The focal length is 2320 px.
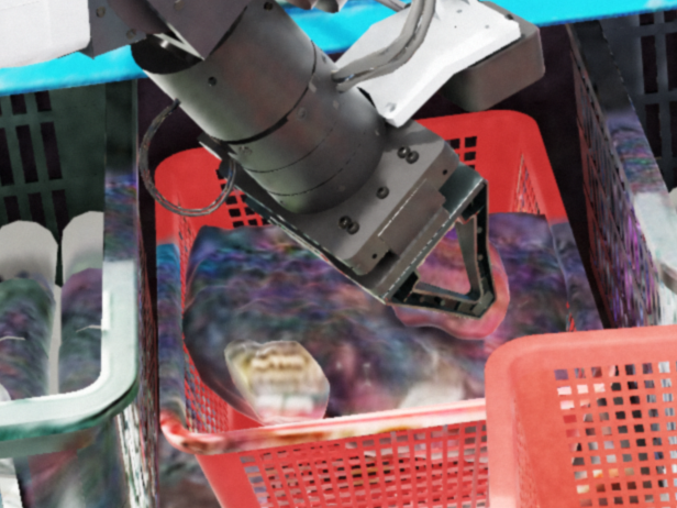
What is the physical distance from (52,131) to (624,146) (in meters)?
0.533

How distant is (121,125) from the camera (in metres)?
1.336

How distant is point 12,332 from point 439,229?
0.553 meters

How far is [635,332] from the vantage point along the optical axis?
114.4 cm

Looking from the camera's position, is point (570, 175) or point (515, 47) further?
point (570, 175)

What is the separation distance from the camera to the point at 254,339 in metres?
1.369

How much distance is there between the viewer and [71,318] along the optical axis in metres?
1.460

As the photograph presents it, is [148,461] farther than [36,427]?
Yes

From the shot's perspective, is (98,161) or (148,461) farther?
(98,161)

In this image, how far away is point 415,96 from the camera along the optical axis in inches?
37.54

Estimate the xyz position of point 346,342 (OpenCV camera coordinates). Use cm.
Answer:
(0.5, 5.1, 134.2)

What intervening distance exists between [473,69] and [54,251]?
0.653 metres

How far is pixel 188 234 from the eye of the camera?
1560 millimetres

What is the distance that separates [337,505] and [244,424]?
153 mm

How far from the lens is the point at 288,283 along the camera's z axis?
1424 millimetres

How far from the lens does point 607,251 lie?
4.952 feet

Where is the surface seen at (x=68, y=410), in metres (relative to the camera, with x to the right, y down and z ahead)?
(-0.128, 0.074, 1.097)

